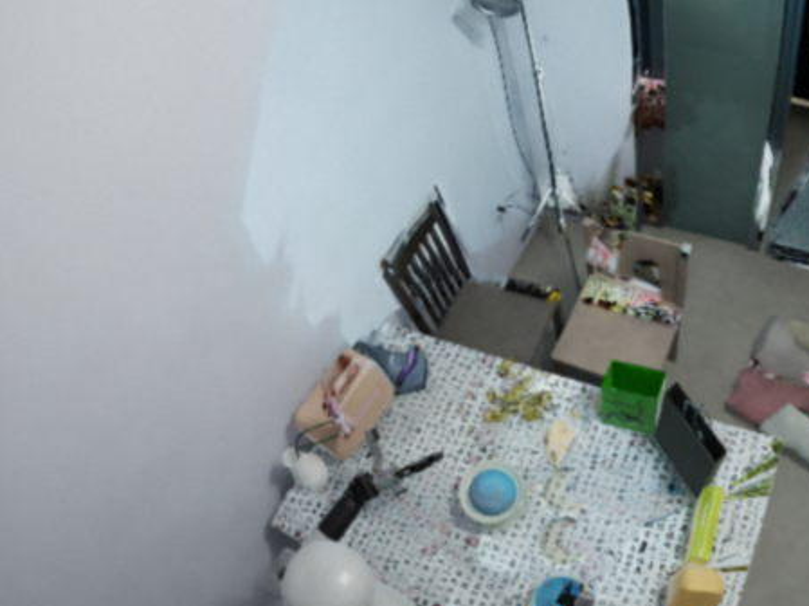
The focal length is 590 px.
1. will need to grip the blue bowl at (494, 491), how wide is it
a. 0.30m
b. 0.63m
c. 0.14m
c. 0.14m
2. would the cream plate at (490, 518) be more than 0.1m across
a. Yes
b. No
a. Yes
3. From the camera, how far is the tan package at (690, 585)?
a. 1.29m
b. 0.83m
a. 1.29m
